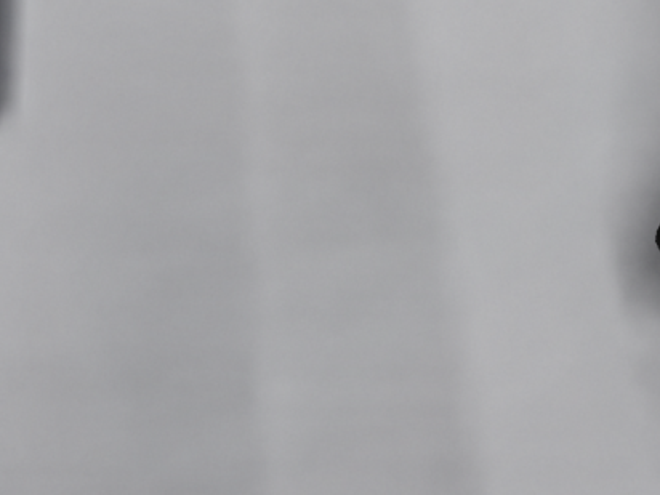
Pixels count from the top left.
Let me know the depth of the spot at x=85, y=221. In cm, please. 9.9 cm
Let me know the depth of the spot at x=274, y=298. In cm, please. 9.7 cm
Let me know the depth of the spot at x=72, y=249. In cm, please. 9.8 cm
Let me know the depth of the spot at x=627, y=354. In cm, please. 9.6 cm
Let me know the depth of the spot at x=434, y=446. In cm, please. 9.1 cm
